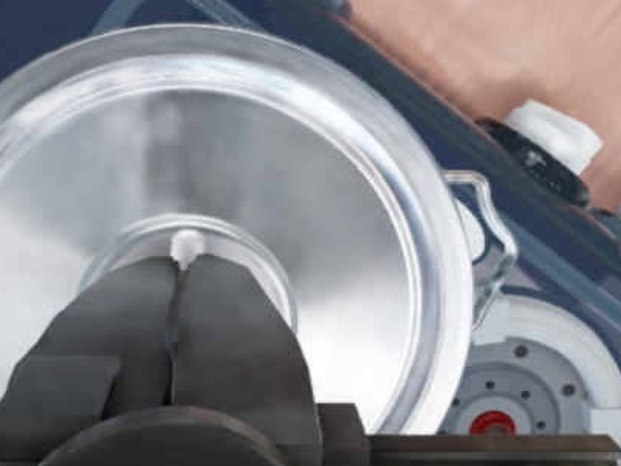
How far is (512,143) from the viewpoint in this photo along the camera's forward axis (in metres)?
0.21

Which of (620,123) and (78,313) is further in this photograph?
(620,123)

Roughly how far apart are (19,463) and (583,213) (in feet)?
0.61

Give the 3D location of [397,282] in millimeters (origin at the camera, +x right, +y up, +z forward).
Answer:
(15, -8, 125)

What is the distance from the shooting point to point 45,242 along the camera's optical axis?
112 millimetres

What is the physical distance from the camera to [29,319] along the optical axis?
4.54 inches

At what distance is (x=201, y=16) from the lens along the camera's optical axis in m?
0.17

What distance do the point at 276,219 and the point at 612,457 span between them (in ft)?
0.19

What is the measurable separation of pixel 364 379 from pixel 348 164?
0.04m

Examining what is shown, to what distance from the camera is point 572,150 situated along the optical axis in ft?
0.70

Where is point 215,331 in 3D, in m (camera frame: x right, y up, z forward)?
(-0.011, -0.012, 0.083)

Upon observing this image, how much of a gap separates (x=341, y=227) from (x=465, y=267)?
0.075 ft

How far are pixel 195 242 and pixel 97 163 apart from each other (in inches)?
0.82

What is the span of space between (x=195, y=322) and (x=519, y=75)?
18.2 centimetres

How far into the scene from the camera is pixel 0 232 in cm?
11.2

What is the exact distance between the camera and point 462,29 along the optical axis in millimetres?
228

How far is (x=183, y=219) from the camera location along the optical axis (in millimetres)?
113

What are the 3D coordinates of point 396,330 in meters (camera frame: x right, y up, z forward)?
(0.015, -0.017, 0.127)

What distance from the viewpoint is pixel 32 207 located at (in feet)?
0.37
